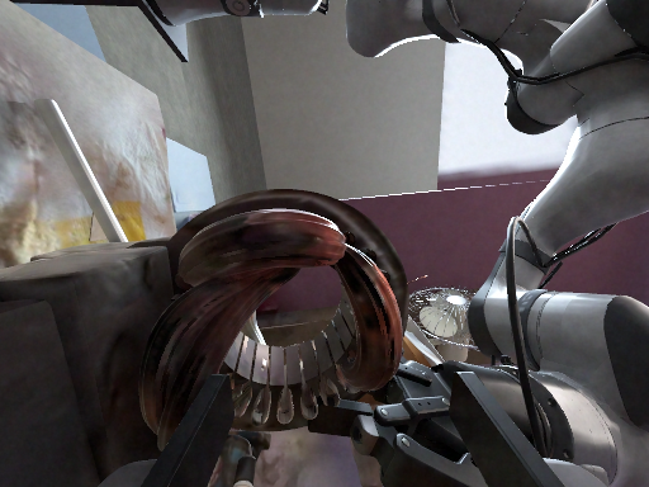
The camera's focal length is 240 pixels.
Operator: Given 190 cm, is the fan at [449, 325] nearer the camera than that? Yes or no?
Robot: yes
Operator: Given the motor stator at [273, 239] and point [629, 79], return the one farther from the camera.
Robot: point [629, 79]
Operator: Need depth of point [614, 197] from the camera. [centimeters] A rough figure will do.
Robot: 28
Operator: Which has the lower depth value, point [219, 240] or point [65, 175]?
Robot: point [219, 240]
